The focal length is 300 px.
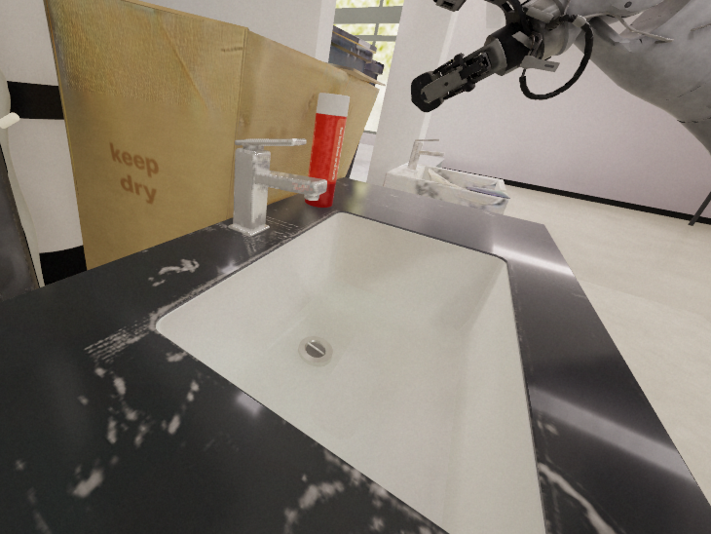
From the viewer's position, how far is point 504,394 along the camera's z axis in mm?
332

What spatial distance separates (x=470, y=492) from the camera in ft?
1.05

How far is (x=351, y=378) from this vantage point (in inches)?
18.23

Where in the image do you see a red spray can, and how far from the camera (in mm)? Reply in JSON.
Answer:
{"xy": [333, 126], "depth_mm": 518}

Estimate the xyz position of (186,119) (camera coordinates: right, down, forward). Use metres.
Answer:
(-0.277, -0.241, 0.405)

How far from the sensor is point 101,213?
23.75 inches

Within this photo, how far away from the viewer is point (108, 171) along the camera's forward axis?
1.727ft

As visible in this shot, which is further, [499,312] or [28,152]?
[28,152]

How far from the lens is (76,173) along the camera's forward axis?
574mm

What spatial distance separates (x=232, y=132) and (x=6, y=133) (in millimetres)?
331

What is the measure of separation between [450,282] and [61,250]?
132.7 cm

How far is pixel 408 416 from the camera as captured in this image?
1.423ft

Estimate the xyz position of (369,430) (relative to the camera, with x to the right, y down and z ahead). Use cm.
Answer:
(0.6, 19.4, 40.4)

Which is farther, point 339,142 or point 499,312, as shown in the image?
point 339,142

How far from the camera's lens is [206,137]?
409 millimetres

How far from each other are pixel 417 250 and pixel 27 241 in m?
0.68

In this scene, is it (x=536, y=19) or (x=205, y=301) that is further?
(x=536, y=19)

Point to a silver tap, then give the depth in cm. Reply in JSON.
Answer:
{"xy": [249, 224], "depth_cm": 41.5}

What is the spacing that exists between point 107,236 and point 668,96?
1.04m
